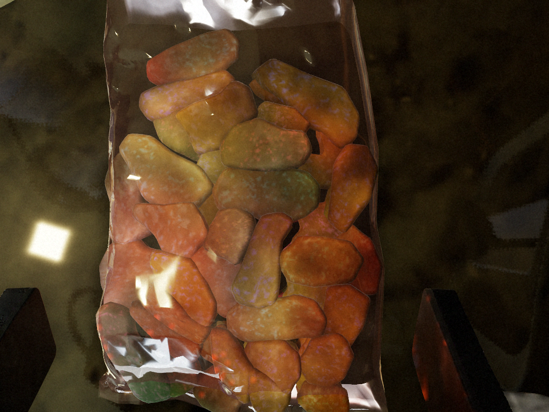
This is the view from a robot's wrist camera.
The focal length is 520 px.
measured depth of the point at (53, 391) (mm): 156
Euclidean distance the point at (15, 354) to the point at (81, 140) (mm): 76
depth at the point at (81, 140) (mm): 162
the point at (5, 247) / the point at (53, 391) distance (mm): 46
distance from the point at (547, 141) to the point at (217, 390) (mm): 124
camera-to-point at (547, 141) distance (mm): 159
